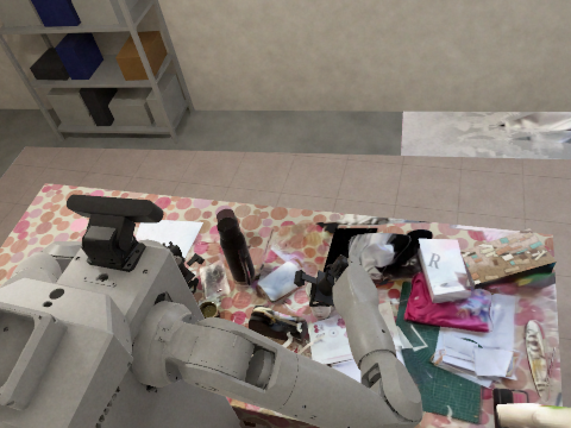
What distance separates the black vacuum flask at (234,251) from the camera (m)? 1.79
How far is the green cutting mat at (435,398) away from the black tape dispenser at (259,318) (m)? 0.63
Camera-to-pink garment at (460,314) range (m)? 1.73
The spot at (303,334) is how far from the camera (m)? 1.77
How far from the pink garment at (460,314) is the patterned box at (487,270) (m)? 0.19
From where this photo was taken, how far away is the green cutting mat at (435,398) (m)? 1.57
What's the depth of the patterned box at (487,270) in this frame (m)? 1.78
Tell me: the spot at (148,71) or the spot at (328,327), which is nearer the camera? spot at (328,327)
